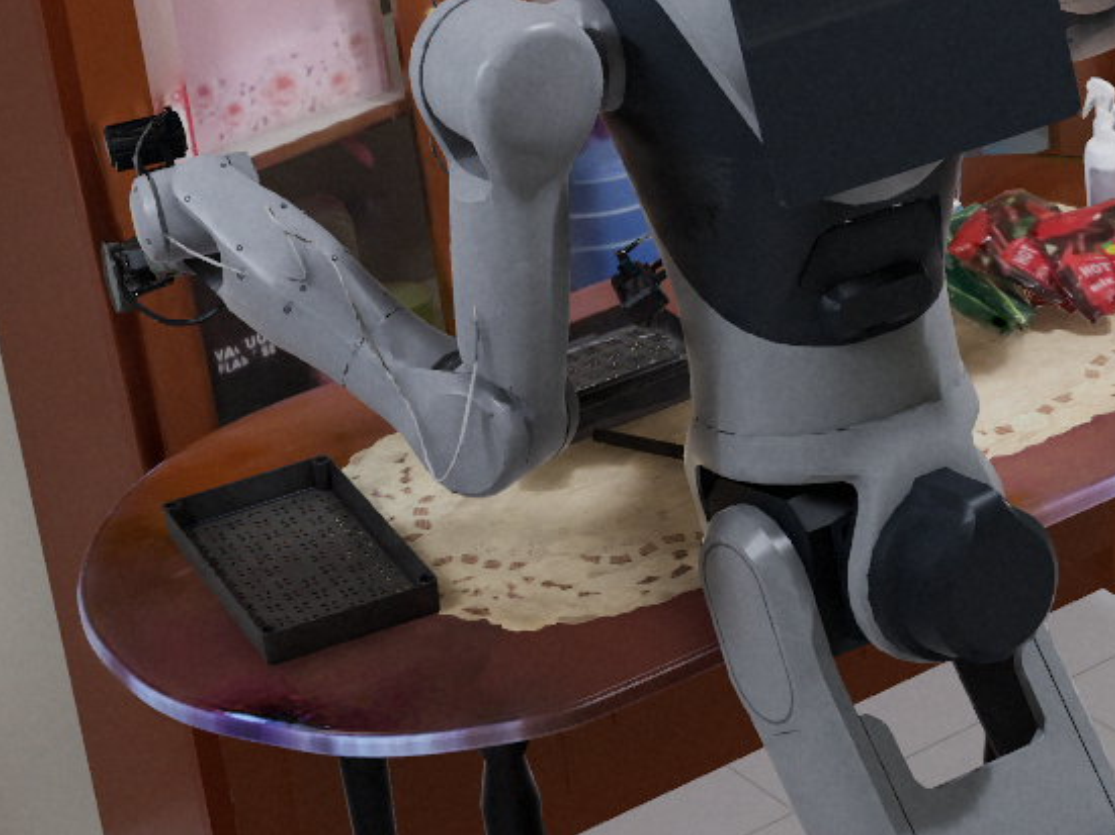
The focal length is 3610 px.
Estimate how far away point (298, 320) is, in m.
2.887
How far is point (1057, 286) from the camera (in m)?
3.492
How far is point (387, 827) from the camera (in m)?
3.622
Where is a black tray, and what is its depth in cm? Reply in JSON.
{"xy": [326, 631], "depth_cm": 315.9}
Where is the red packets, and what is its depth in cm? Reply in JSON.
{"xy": [1059, 271], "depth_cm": 349.3}
